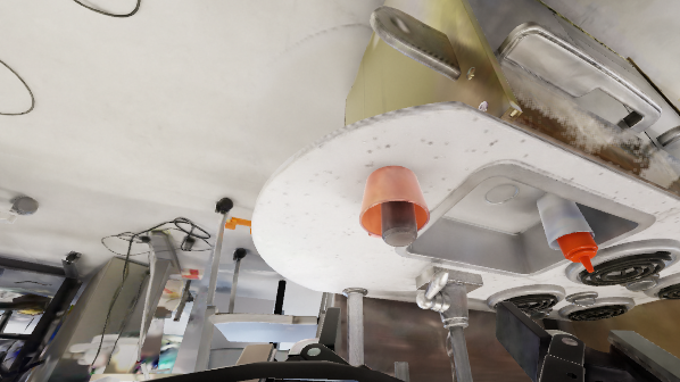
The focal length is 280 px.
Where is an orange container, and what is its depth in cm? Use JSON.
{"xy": [387, 183], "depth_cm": 21.7}
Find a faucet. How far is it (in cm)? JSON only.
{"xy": [462, 356], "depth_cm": 37.2}
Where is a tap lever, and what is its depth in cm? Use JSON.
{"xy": [442, 275], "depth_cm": 36.5}
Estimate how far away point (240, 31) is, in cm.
64.5
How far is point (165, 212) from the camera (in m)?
1.235
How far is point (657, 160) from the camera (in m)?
0.322
